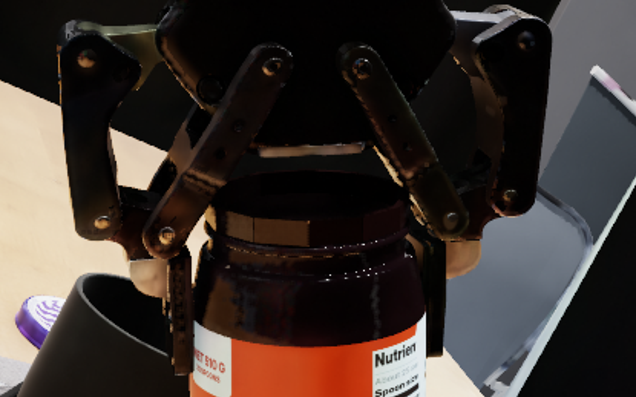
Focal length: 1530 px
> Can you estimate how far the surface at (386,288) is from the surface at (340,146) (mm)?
That's roughly 44 mm.
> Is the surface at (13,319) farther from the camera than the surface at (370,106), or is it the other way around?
The surface at (13,319), I'd say.
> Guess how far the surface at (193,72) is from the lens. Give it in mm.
The camera is 429 mm from the surface at (193,72).
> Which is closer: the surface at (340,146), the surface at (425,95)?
Should be the surface at (340,146).
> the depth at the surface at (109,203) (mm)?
431 mm or so.
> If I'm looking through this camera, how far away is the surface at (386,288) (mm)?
436 mm.
